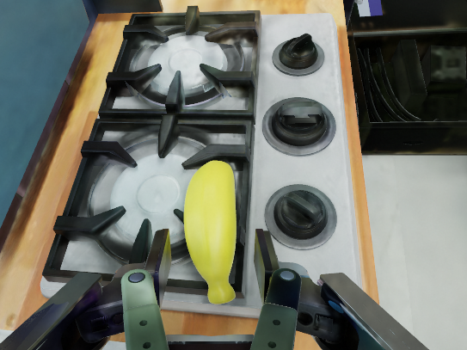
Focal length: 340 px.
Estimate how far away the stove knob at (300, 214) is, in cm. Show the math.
Real size ≈ 3.7 cm
Edges: (273, 214), (328, 214)
Size in the image = 328 - 273 = 55 px
Distance = focal length · real size / size in the image = 340 · 3.7 / 55 = 22.9 cm
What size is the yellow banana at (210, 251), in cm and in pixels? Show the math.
Real size ≈ 8.6 cm
Edges: (210, 161), (210, 302)
Size in the image = 302 - 161 = 141 px
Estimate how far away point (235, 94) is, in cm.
29.4
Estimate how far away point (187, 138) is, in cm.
27.4
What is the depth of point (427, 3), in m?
1.018
